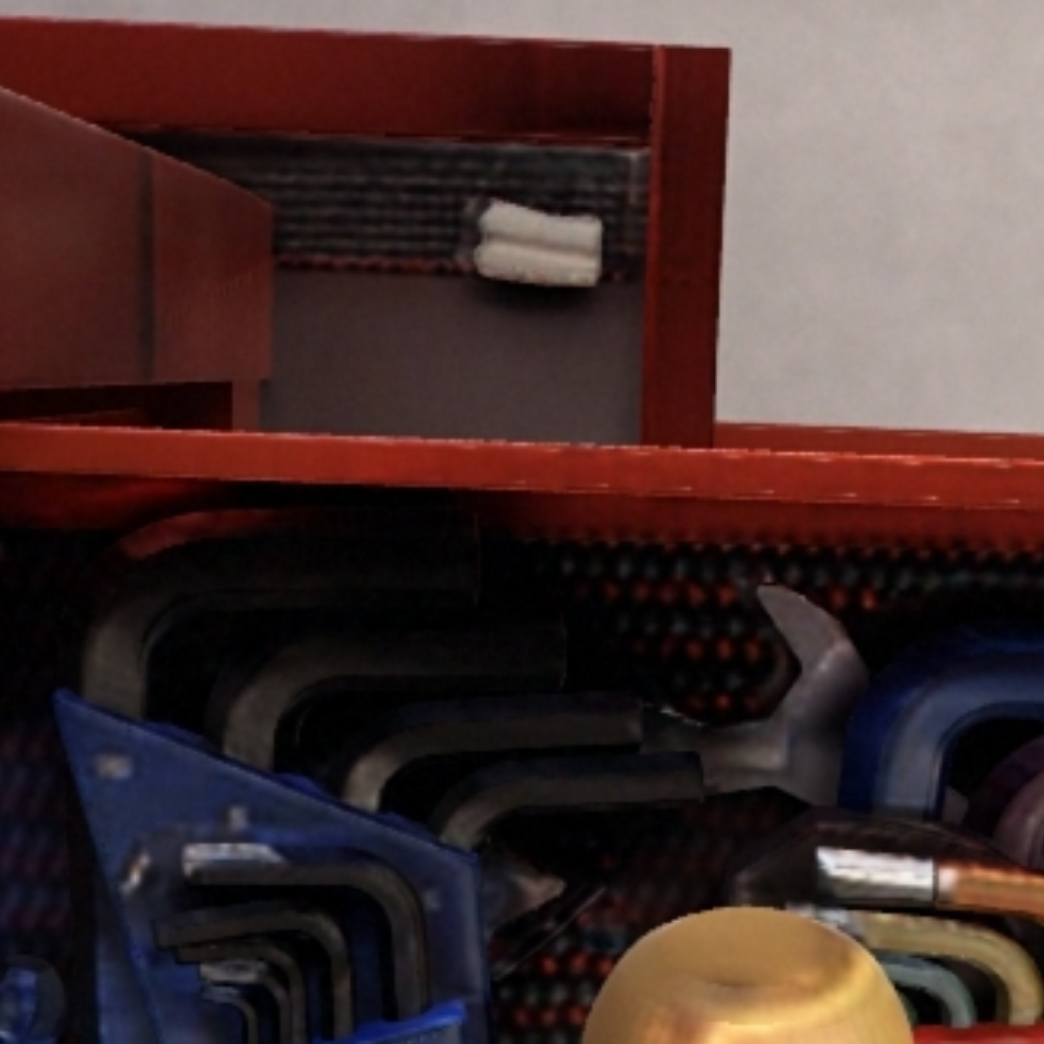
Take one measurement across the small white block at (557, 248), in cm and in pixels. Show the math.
Actual span ≈ 1.9 cm
Endpoints: (483, 238), (601, 254)
Span in pixels = √((601 − 483)² + (254 − 238)²) = 119 px
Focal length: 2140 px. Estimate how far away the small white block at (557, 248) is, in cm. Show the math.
Depth = focal length × actual span ÷ span in pixels = 2140 × 1.9 ÷ 119 = 34.2 cm
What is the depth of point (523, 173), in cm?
34.1
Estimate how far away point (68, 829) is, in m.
0.229
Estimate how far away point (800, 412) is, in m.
1.024
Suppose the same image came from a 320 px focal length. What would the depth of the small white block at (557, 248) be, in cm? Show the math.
Depth = focal length × actual span ÷ span in pixels = 320 × 1.9 ÷ 119 = 5.1 cm
